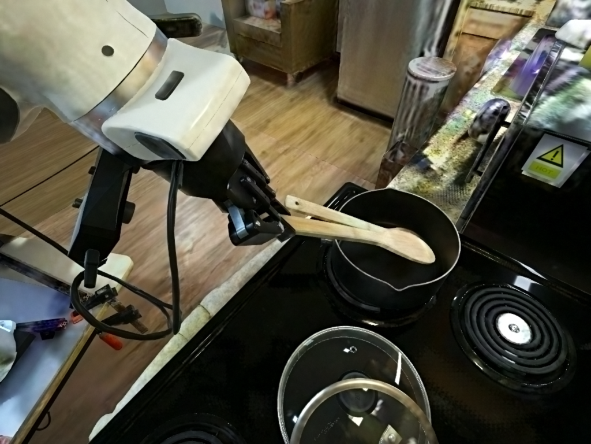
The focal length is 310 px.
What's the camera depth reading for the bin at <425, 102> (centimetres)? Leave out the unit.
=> 167
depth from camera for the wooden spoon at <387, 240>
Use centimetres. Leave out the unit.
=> 43
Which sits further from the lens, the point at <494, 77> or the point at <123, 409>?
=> point at <494, 77>
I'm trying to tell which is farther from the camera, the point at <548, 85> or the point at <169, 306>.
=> point at <548, 85>
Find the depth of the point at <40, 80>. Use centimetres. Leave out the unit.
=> 17
